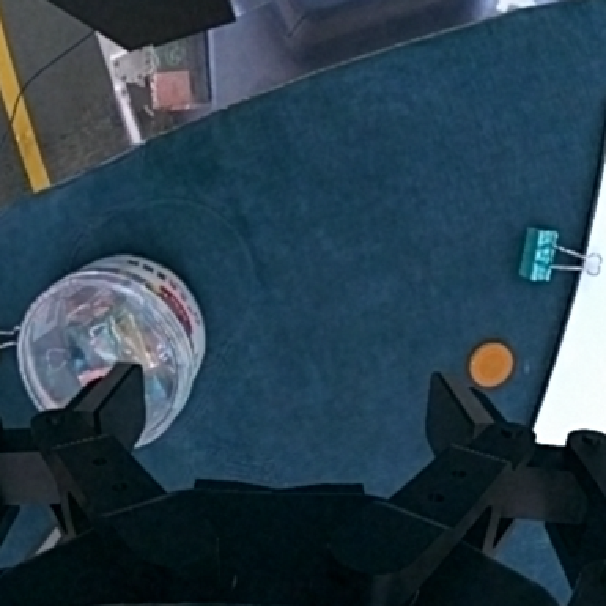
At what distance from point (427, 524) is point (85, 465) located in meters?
0.056

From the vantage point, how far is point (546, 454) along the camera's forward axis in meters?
0.108

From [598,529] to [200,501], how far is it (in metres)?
0.073

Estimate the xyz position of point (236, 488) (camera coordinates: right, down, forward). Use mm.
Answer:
(-12, 34, 92)

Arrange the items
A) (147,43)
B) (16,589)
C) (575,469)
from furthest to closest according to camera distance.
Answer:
(147,43) → (575,469) → (16,589)

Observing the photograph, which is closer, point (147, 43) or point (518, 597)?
point (518, 597)

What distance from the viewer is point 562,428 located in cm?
35.3

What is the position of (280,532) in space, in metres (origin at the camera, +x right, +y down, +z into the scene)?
(-0.003, 0.036, 0.078)

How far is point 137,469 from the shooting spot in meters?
0.083

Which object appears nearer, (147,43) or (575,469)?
(575,469)

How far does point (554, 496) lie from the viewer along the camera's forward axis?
102 millimetres

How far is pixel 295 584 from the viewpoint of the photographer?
0.067 metres

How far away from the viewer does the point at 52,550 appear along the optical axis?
0.069 m

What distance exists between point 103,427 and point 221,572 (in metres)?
0.062

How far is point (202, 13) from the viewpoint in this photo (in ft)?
1.716

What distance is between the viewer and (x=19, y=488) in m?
0.102
